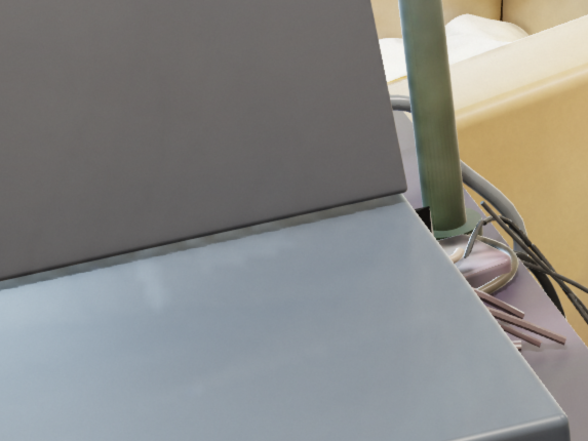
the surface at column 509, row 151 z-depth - 205 centimetres
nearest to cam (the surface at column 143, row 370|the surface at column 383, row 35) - The surface at column 143, row 370
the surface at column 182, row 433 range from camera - 121 centimetres
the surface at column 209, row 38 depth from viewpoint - 139 centimetres
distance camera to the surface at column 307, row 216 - 142 centimetres
